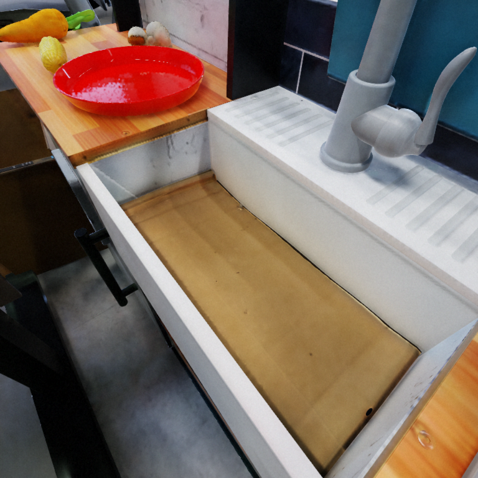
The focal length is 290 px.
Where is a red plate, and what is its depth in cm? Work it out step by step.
Position in the image: (131, 79)
Edge pixels: (54, 85), (202, 76)
Apparent span = √((202 − 54)² + (85 − 76)²) = 148 px
True span ≈ 18.0 cm
Depth = focal length × true span ÷ apparent span = 290 × 18.0 ÷ 148 = 35.3 cm
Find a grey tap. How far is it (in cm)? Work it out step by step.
Position in the image: (393, 20)
Edge pixels: (369, 33), (401, 44)
Apparent span = √((401 − 369)² + (44 − 33)²) = 34 px
True span ≈ 2.3 cm
Depth = focal length × true span ÷ apparent span = 290 × 2.3 ÷ 34 = 19.6 cm
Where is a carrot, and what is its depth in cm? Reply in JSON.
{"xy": [33, 27], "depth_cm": 46.0}
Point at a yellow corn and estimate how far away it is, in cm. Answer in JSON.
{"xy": [49, 51], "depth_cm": 36.9}
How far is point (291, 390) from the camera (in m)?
0.23
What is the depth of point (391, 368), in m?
0.24
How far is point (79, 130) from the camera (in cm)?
30.6
